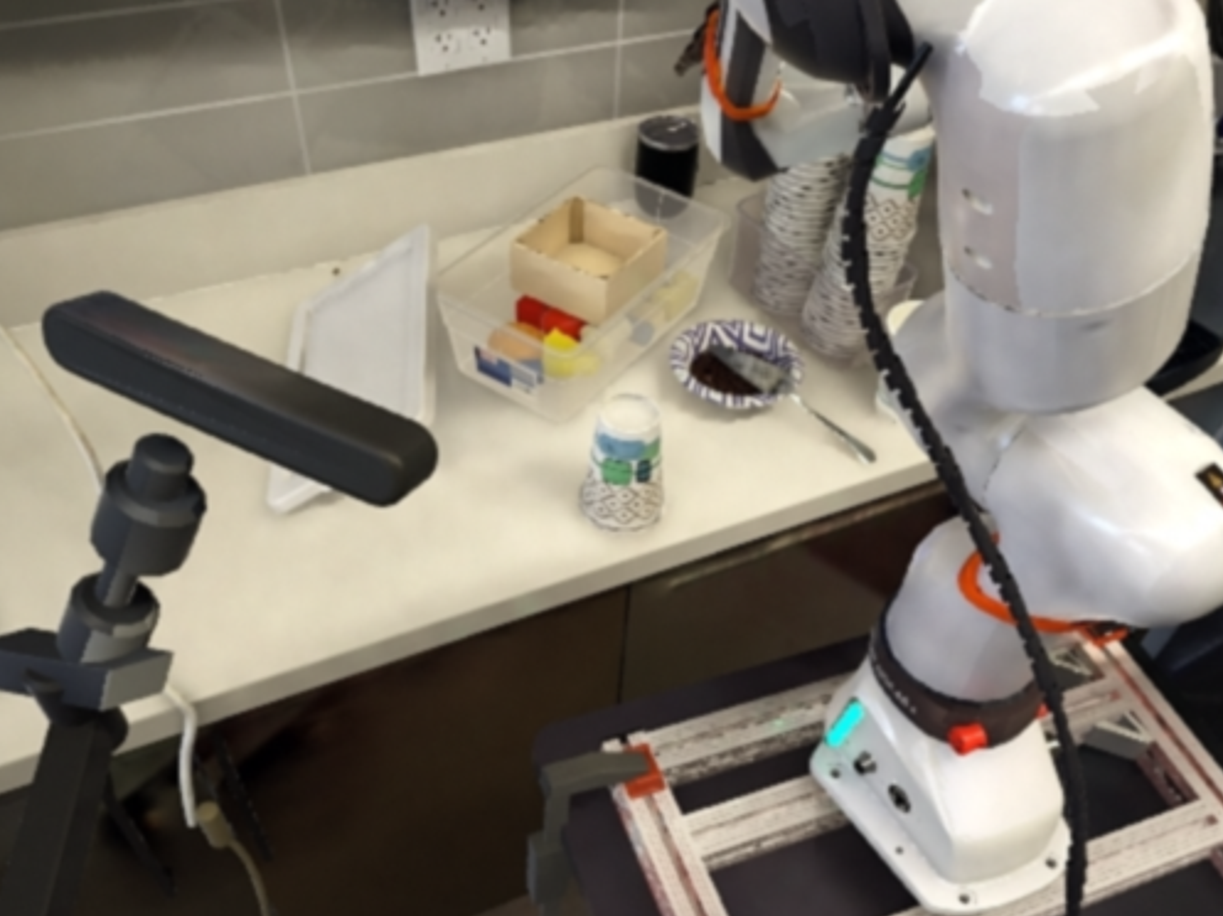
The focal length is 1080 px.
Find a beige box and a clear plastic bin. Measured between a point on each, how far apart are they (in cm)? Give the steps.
Beige box: at (604, 267), depth ≈ 129.5 cm
Clear plastic bin: at (490, 363), depth ≈ 117.7 cm
Gap in the image plane ≈ 18.5 cm
Depth gap = 129.5 − 117.7 = 11.8 cm
Distance = √(gap in the image plane² + depth gap²) = √(18.5² + 11.8²) = 21.9 cm
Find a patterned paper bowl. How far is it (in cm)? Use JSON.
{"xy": [697, 343], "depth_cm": 125.1}
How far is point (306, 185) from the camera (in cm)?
127.2
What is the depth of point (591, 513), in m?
1.09
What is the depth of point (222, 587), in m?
1.02
